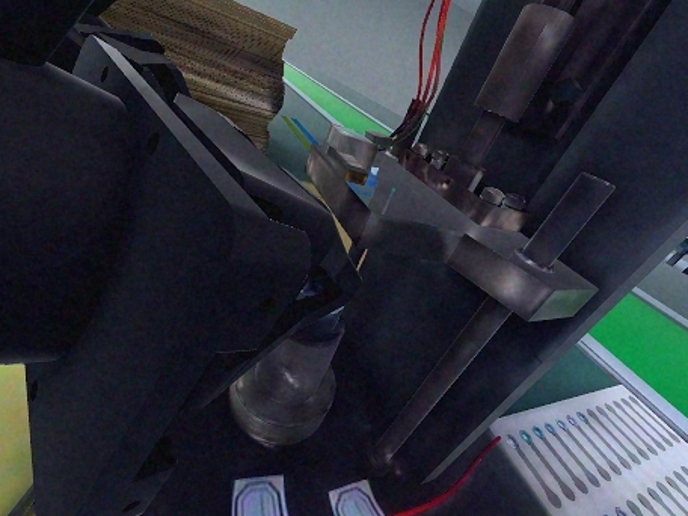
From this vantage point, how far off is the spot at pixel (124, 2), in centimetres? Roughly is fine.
Close to 35 cm.

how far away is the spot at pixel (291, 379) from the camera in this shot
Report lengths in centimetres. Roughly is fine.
Maybe 15 cm.

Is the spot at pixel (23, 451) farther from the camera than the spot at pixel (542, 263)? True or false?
True.

